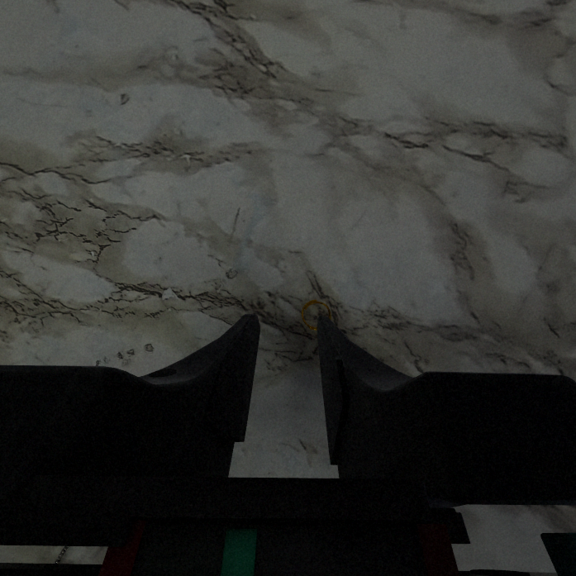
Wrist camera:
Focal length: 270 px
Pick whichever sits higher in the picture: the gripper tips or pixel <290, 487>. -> In the picture, the gripper tips appear higher than pixel <290, 487>.
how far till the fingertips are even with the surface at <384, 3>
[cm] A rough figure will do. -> Moving straight along its axis, the tool tip reaches the level of the surface at <384, 3> after 18 centimeters.
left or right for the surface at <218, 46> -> Compared with the jaws, the surface at <218, 46> is off to the left.
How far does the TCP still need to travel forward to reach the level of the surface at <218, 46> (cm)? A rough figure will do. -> The along-axis distance from the fingertips to the surface at <218, 46> works out to 15 centimeters.
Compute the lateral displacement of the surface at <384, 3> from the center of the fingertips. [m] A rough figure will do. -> In the left-right direction, the surface at <384, 3> is displaced from the claw by 0.06 meters right.
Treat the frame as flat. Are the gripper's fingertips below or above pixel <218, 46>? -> The gripper's fingertips appear below pixel <218, 46> in the frame.
